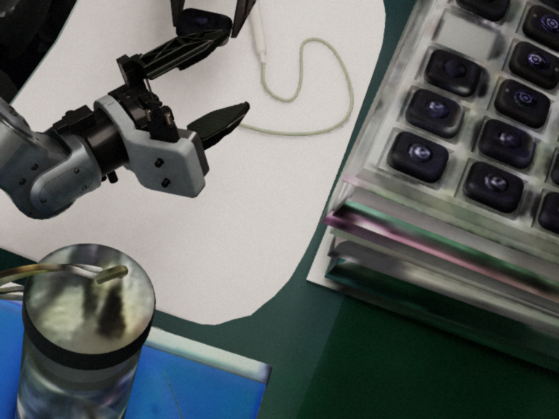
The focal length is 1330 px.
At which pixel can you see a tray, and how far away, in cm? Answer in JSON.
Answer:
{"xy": [451, 247], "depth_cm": 113.4}

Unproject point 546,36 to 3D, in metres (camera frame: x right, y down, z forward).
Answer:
(0.255, -0.165, 1.267)

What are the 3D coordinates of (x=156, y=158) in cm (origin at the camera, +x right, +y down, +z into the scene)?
(-9.2, -3.8, 99.9)

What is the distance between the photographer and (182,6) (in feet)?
4.025

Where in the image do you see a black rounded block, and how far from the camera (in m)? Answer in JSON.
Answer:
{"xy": [459, 77], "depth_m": 1.204}

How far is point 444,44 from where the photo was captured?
4.077 feet

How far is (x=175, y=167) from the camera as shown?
0.996 metres

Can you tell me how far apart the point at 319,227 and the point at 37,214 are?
0.305m

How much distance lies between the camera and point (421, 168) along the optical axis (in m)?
1.130

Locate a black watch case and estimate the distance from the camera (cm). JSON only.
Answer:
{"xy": [544, 70], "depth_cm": 123.7}

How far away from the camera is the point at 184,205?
1210 mm

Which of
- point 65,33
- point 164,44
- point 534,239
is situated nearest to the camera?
point 164,44

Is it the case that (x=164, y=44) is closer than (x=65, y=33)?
Yes

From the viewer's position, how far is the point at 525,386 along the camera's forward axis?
1.171 metres

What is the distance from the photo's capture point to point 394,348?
116.7 cm

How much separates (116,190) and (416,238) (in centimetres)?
27.6

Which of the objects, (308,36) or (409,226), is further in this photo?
(308,36)

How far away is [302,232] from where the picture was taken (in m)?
1.220

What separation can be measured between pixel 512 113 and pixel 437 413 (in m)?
0.278

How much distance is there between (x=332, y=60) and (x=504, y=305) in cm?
33.3
